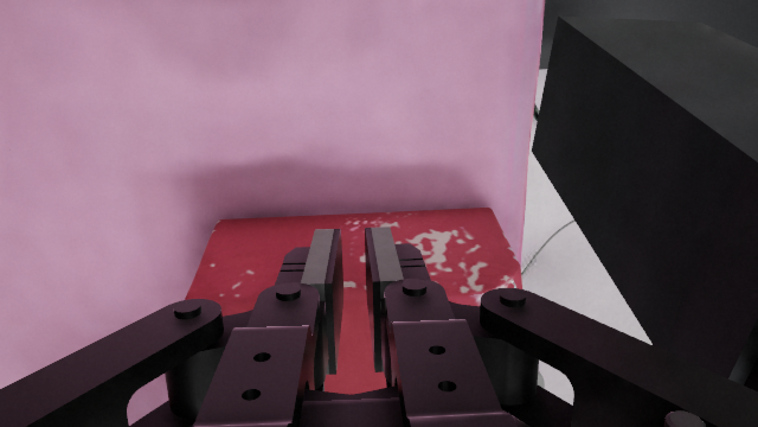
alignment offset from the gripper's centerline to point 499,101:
5 cm right and 3 cm up
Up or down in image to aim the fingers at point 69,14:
up
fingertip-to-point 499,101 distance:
10 cm
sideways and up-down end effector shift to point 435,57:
3 cm right and 5 cm up
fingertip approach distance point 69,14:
7 cm
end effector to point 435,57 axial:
7 cm
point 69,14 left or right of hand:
left
